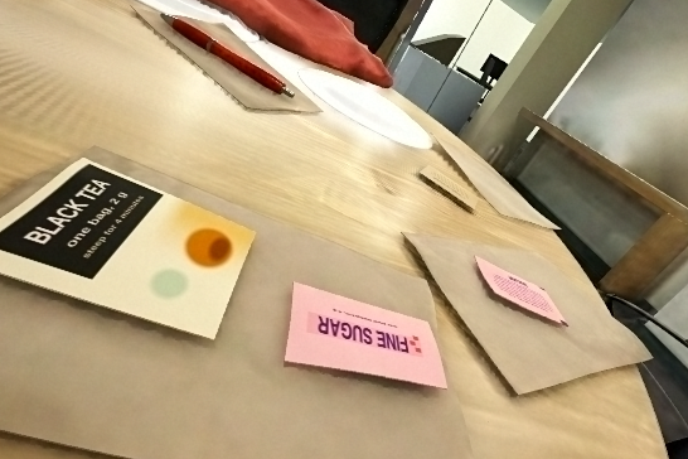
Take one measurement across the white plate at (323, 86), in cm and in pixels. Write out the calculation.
Real size ≈ 18.7 cm
Edge pixels: (298, 70), (432, 144)
Apparent size = √((432 - 298)² + (144 - 70)²) = 153 px
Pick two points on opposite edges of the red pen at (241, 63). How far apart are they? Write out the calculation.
Real size ≈ 13.8 cm
Edge pixels: (160, 13), (293, 95)
Apparent size = √((293 - 160)² + (95 - 13)²) = 156 px
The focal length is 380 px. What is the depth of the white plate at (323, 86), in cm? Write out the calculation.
Distance from the camera = focal length × real size / apparent size = 380 × 18.7 / 153 = 46.4 cm
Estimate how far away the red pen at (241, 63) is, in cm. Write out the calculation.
Distance from the camera = focal length × real size / apparent size = 380 × 13.8 / 156 = 33.6 cm
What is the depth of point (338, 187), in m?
0.249
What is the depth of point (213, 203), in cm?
16.3
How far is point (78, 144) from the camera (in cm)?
15.9
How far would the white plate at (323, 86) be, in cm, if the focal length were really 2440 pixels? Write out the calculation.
Distance from the camera = focal length × real size / apparent size = 2440 × 18.7 / 153 = 298.2 cm
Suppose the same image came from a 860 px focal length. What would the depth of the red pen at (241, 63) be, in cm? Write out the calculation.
Distance from the camera = focal length × real size / apparent size = 860 × 13.8 / 156 = 76.1 cm
